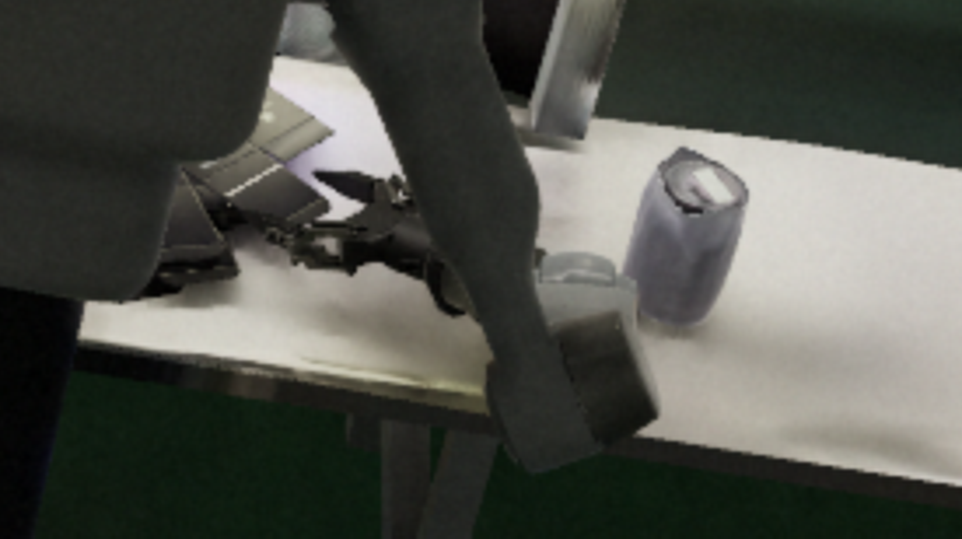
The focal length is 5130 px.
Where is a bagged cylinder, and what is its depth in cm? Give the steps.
Location: (683, 271)
Opposite edges: (662, 321), (706, 157)
Size in pixels = √((706 - 662)² + (321 - 157)²) = 170 px
Actual size ≈ 14.0 cm
Distance from the camera = focal length × actual size / size in pixels = 5130 × 14.0 / 170 = 422.5 cm
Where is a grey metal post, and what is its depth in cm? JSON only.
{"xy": [571, 89], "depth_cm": 439.0}
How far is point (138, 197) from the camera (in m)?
3.742
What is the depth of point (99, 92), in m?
3.654
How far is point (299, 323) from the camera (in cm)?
415.3
